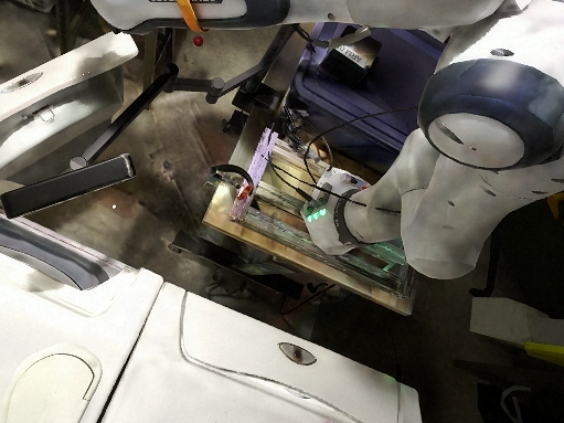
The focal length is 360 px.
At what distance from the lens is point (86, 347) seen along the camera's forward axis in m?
0.627

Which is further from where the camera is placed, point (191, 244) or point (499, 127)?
point (191, 244)

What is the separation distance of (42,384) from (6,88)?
1.961ft

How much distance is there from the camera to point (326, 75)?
87.1cm

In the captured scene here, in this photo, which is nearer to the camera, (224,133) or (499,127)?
(499,127)

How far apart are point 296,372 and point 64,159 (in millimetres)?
854

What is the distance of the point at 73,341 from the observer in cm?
62.0

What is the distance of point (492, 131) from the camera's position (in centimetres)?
27.9

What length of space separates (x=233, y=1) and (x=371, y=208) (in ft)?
1.596

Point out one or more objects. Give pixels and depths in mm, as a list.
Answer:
- washer door [29,147]: 743 mm

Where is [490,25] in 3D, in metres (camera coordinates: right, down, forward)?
(0.160, -0.145, 0.287)

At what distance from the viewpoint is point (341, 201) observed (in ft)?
2.638

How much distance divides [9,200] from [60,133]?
17.79 inches

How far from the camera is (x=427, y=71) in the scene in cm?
100.9

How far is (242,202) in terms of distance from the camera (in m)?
0.863

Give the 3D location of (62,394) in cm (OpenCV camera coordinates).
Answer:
(-37.4, 30.8, 59.4)

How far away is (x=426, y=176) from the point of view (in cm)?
59.2

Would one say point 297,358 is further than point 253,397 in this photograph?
Yes
